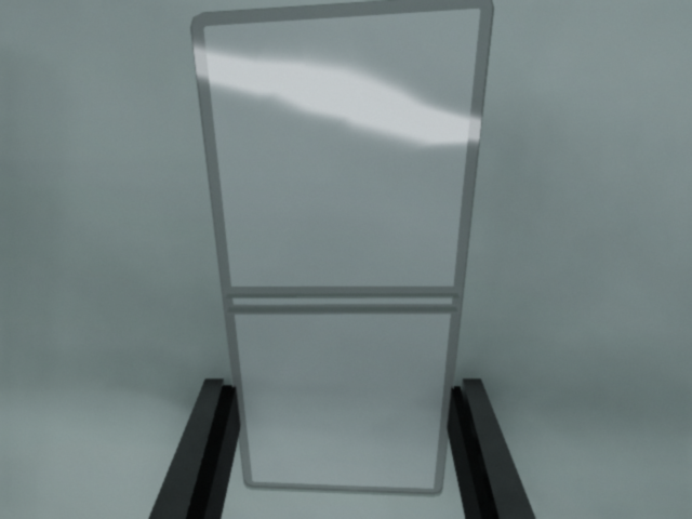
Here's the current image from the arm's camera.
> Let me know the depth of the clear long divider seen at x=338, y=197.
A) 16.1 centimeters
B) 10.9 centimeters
B
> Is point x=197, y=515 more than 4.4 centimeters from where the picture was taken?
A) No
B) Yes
B
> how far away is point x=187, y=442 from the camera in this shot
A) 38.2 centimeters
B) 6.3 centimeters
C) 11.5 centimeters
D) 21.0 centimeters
C
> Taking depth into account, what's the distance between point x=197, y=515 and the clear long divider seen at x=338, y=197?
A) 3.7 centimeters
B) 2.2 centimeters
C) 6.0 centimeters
C
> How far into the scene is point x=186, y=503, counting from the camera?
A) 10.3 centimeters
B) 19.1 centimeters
A
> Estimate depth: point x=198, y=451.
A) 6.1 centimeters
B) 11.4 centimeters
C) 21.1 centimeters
B
